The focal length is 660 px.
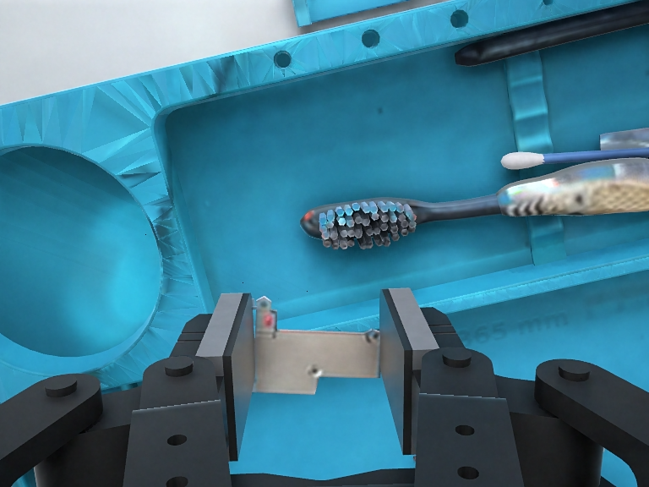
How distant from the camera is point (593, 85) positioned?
0.640ft

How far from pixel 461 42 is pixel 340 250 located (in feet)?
0.232

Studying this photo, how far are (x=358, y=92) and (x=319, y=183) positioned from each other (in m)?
0.029

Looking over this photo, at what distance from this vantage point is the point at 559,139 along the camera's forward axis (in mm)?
199

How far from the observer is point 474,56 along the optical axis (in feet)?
0.606

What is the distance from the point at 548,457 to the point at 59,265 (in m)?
0.154

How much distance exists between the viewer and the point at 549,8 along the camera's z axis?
0.585 ft

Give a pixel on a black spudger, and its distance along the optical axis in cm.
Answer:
(502,50), 18.4 cm

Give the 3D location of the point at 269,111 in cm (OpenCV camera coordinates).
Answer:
(-1.6, -3.9, 19.3)

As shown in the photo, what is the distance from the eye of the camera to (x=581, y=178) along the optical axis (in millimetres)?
189

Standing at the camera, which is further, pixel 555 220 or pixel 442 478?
pixel 555 220

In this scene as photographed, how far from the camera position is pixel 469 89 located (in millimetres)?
194

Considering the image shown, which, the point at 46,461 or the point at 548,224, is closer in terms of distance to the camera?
the point at 46,461

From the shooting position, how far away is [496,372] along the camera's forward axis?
0.217 metres

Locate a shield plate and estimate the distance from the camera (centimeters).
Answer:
[302, 372], 16.1 centimeters

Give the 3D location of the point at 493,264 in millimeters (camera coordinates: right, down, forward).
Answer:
(53, 7, 208)

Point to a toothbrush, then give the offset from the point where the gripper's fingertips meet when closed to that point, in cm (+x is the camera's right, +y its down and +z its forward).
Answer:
(587, 185), offset (7.7, -3.9, 3.5)

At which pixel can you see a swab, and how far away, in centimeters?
(513, 159), 19.3 centimeters

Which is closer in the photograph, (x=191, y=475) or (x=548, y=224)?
(x=191, y=475)

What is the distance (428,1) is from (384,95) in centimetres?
2.9

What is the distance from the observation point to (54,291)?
0.670ft
